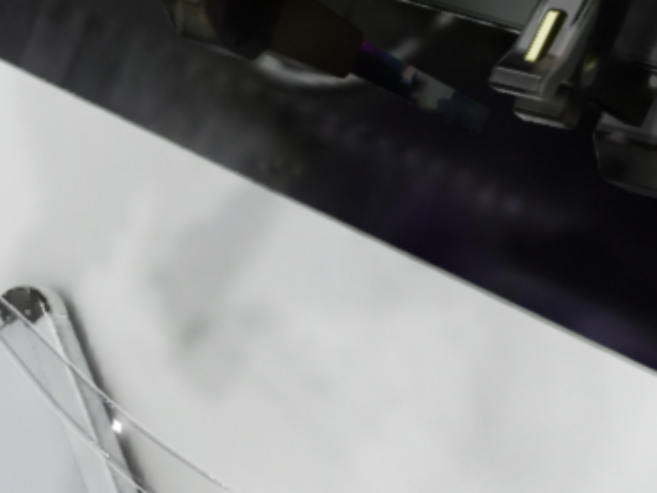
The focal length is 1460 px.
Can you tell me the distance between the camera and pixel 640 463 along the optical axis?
0.47m

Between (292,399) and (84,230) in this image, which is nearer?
(292,399)

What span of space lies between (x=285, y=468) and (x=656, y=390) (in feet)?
0.46

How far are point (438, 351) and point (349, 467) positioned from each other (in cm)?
5.3

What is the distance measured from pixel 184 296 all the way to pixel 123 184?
0.06m

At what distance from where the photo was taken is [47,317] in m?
0.59

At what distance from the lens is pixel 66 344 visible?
0.59 meters

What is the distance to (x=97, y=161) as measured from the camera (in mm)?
609

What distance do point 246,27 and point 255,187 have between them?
0.08 m

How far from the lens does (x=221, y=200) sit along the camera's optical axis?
1.875 feet

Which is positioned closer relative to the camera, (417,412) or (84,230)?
(417,412)

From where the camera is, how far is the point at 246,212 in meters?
0.56

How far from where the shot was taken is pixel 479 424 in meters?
0.50

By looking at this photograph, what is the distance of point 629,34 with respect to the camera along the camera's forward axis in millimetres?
451

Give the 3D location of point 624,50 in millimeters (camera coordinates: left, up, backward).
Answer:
(-92, 61, -451)

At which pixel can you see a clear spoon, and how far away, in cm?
[164, 467], 46.0 cm

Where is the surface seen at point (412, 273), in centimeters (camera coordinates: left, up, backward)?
(-3.0, -0.9, -52.2)
